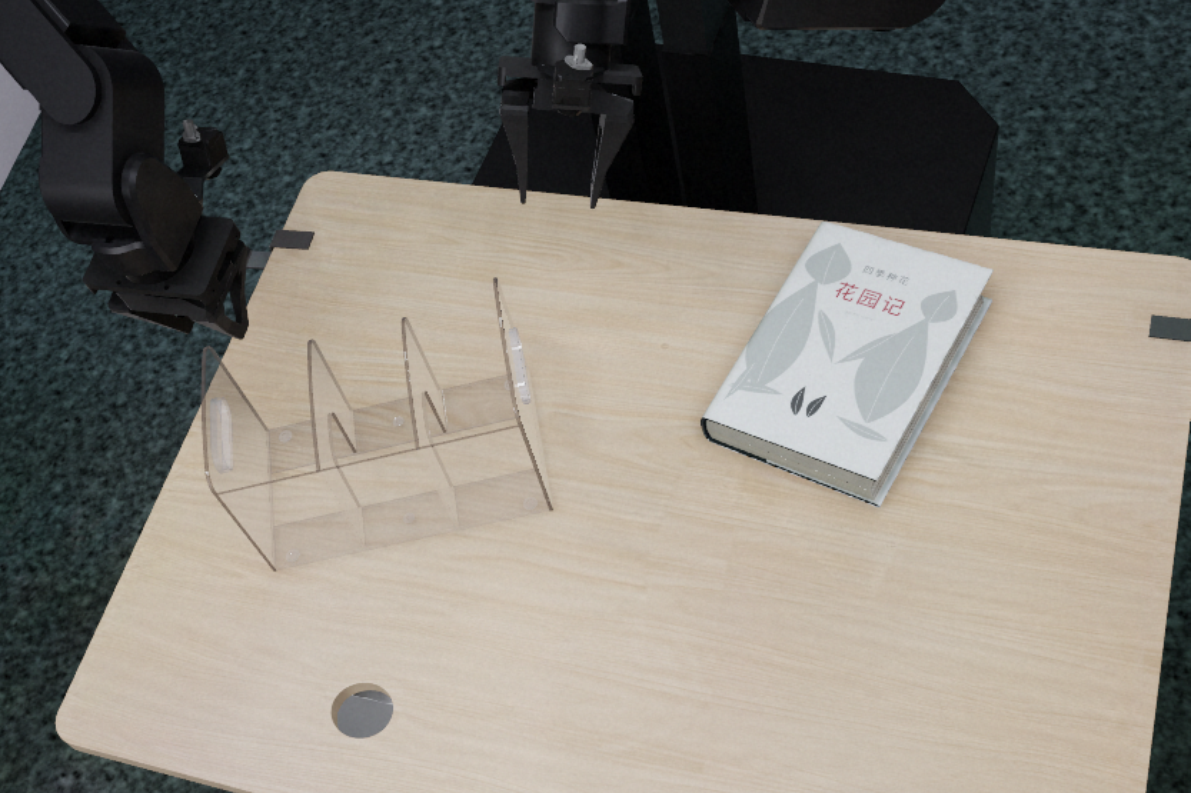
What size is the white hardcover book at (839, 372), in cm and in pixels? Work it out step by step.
Actual size ≈ 21.6 cm
Opposite edges: (786, 471), (909, 245)
Apparent size = sqrt((909 - 786)^2 + (471 - 245)^2) = 257 px
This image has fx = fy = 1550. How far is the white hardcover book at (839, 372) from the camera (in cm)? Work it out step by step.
Depth = focal length * actual size / apparent size = 1550 * 21.6 / 257 = 130.3 cm
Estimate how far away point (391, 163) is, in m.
2.384
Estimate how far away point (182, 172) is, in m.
1.121
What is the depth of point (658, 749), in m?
1.120
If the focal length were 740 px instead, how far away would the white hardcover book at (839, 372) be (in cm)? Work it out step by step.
Depth = focal length * actual size / apparent size = 740 * 21.6 / 257 = 62.2 cm
